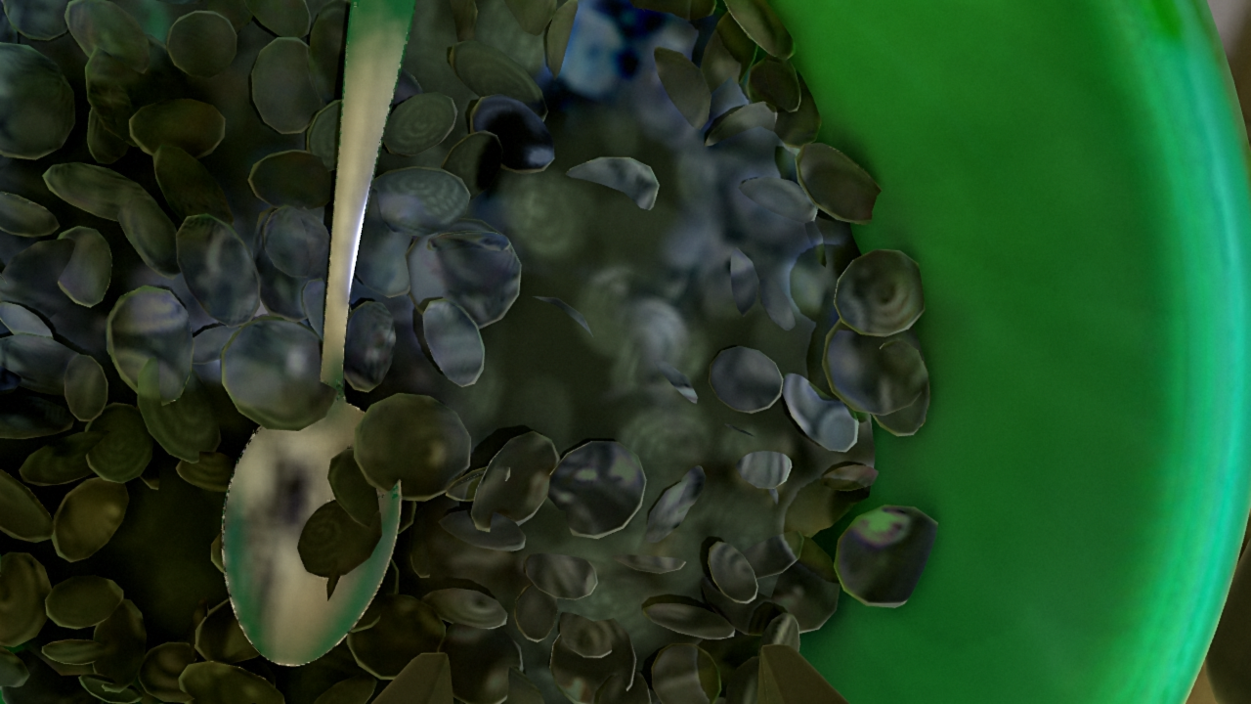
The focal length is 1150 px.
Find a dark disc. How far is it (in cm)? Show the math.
Position in the image: (599, 470)
Edges: (558, 508), (642, 468)
Apparent size = √((642 - 558)² + (508 - 468)²) = 93 px
True size ≈ 2.2 cm
Distance = focal length × true size / apparent size = 1150 × 2.2 / 93 = 27.2 cm
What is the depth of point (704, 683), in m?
0.289
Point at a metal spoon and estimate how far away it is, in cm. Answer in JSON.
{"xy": [270, 506], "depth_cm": 26.2}
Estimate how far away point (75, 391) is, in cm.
25.9
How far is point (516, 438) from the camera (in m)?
0.258
